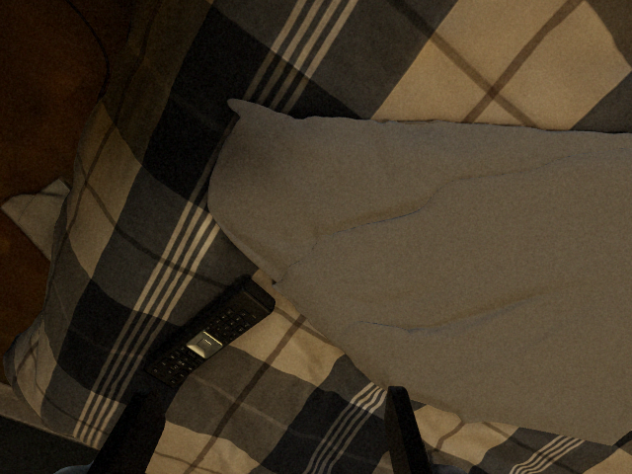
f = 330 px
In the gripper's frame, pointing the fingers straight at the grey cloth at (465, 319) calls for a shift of 191 millimetres to the right and 136 millimetres down.
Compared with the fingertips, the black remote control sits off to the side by 107 millimetres to the left.
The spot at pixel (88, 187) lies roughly 357 millimetres from the fingertips.
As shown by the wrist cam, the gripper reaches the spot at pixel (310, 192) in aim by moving up.
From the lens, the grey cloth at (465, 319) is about 387 millimetres away.
